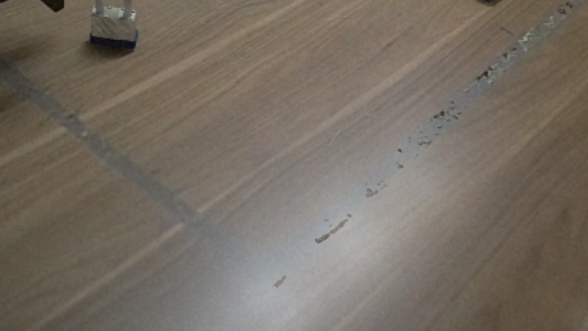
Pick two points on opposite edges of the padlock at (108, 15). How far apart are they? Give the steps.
Real size ≈ 4.8 cm
Edges: (91, 14), (135, 17)
Size in pixels = √((135 - 91)² + (17 - 14)²) = 44 px
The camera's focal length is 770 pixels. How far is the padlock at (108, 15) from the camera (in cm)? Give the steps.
Depth = focal length × real size / size in pixels = 770 × 4.8 / 44 = 84.0 cm
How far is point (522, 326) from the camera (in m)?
0.69
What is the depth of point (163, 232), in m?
0.71
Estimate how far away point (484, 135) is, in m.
0.88
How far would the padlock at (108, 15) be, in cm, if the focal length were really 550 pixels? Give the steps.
Depth = focal length × real size / size in pixels = 550 × 4.8 / 44 = 60.0 cm
